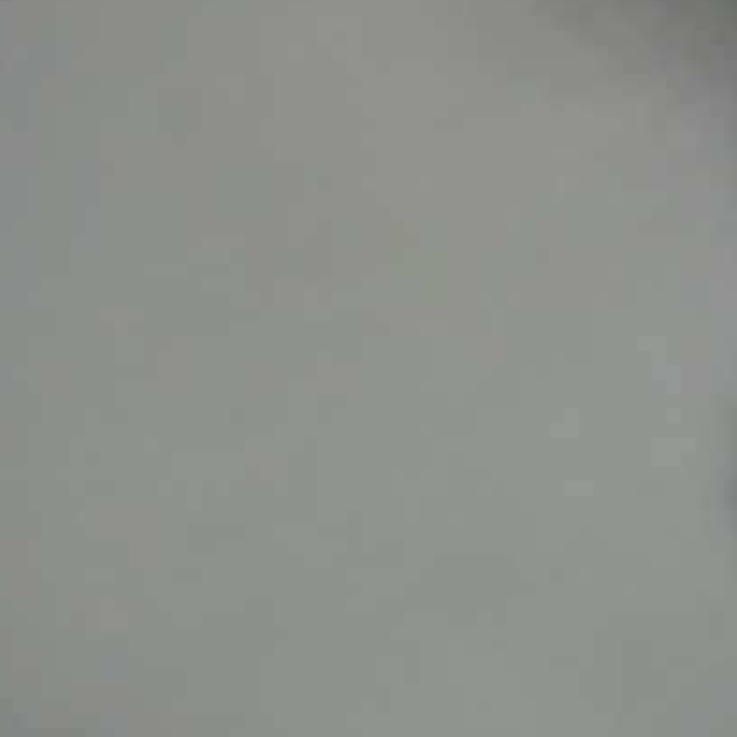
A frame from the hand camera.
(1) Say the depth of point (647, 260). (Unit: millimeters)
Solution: 471 mm
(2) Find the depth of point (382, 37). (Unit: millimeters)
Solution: 496 mm
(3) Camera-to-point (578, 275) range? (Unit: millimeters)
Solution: 468 mm
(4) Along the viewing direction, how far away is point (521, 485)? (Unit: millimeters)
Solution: 443 mm
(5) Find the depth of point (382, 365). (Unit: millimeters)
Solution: 455 mm
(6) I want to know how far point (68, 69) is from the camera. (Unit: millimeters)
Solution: 487 mm
